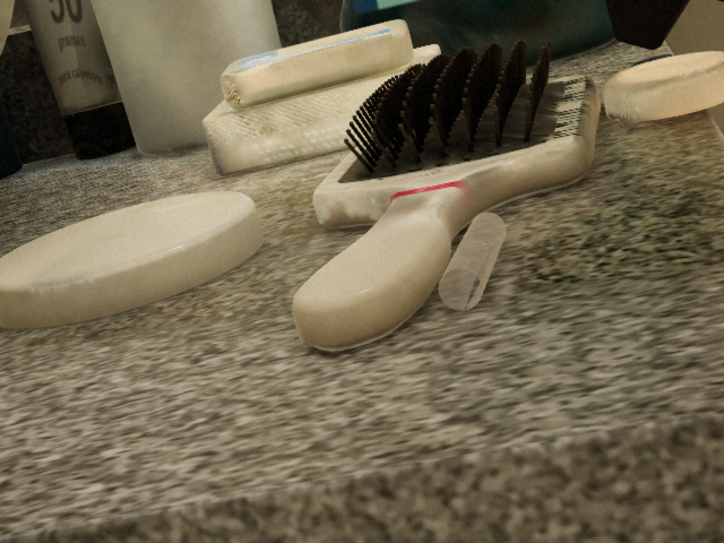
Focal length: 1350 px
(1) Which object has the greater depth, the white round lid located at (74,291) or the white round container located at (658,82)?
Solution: The white round container
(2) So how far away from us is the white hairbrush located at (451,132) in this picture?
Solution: 0.415 m
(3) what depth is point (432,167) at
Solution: 0.399 m
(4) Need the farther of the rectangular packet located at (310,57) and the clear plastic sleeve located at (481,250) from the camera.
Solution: The rectangular packet
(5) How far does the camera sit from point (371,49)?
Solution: 0.530 m
